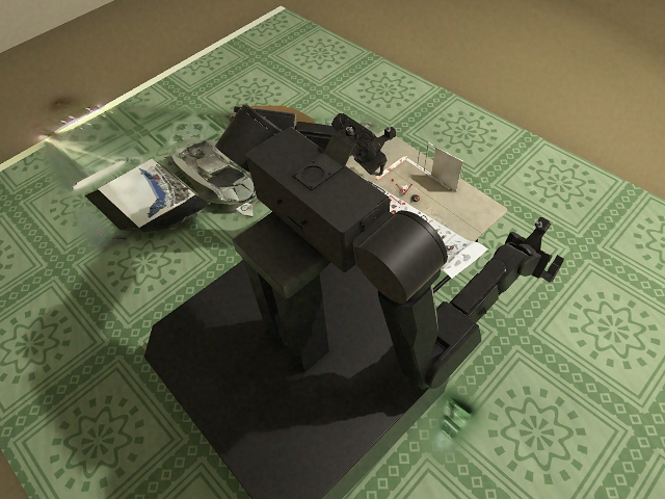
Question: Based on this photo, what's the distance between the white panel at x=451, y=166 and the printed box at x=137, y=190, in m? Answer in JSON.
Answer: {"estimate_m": 1.12}

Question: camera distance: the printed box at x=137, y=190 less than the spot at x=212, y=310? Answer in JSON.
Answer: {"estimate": false}

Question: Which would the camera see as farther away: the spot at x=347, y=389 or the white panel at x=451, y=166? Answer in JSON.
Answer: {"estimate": "white panel at x=451, y=166"}

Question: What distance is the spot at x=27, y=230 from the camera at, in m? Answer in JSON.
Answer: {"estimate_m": 1.84}

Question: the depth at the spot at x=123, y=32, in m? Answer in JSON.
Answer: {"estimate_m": 2.60}

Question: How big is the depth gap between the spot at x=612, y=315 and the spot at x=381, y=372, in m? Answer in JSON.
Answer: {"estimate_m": 0.32}

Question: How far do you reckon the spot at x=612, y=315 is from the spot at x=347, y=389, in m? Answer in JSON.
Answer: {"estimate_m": 0.89}

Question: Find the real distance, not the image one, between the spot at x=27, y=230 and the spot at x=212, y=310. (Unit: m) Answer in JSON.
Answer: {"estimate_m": 0.98}

